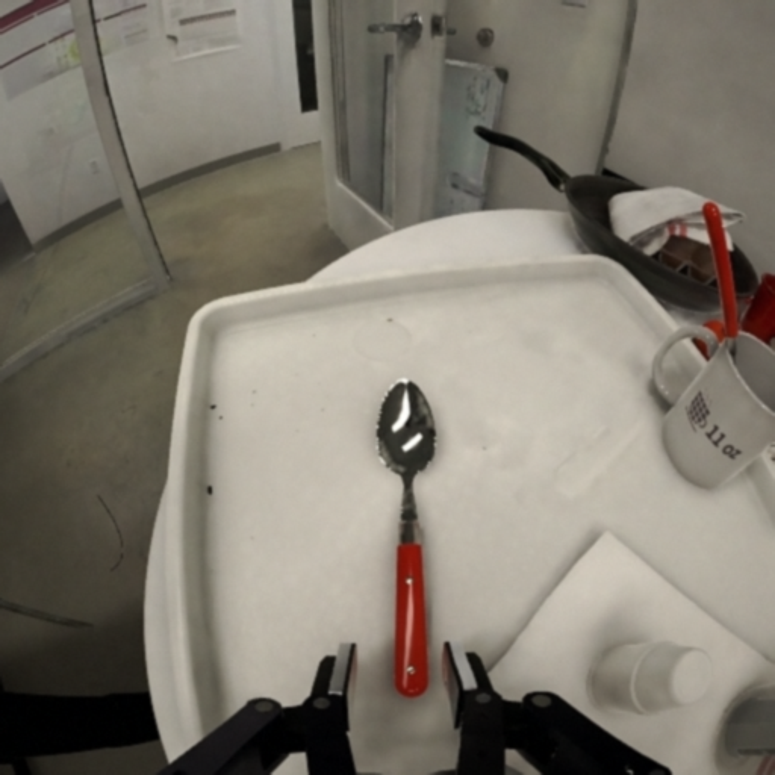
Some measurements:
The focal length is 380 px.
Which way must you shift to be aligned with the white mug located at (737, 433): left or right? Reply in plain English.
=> I'd say right.
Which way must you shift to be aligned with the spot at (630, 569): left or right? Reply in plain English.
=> I'd say right.
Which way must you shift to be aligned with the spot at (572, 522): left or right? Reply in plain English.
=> I'd say right.
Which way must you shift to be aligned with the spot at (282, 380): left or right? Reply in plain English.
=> I'd say left.
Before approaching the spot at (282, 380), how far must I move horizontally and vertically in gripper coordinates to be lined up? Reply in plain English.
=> Go 86mm left and 129mm up.
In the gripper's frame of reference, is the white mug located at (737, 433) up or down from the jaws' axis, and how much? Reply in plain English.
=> Shift 87mm up.
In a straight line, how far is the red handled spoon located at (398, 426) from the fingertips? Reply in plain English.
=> 146mm in a straight line.
